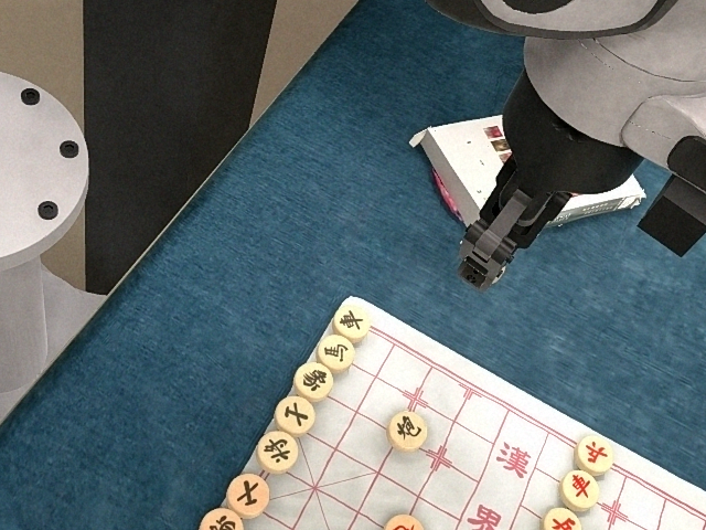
The spot at pixel [509, 170] lies at roughly 50.8 cm from the camera.
Looking through the camera, the spot at pixel [372, 460] is about 60.1 cm away.
The spot at pixel [107, 223] is farther from the camera than the spot at pixel [121, 53] by 27.7 cm.
Given the spot at pixel [637, 116] and the spot at pixel [134, 80], the farther one from the lens is the spot at pixel [134, 80].
The actual distance between the spot at pixel [637, 116] and the spot at pixel [107, 223] is close to 94.7 cm.
Along the camera's viewing axis, the spot at pixel [610, 102] is 41.2 cm out.
